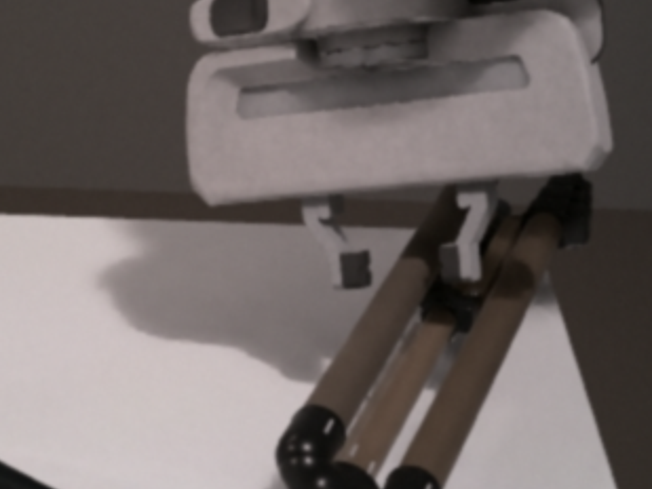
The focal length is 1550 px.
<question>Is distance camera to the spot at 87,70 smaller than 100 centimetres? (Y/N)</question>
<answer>N</answer>
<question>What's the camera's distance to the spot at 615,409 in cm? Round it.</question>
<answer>about 211 centimetres</answer>
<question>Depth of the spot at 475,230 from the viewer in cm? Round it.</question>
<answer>about 71 centimetres</answer>
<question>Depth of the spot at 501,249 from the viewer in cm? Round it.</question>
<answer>about 82 centimetres</answer>
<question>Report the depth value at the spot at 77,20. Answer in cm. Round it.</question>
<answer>about 260 centimetres</answer>
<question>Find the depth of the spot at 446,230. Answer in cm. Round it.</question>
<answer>about 79 centimetres</answer>
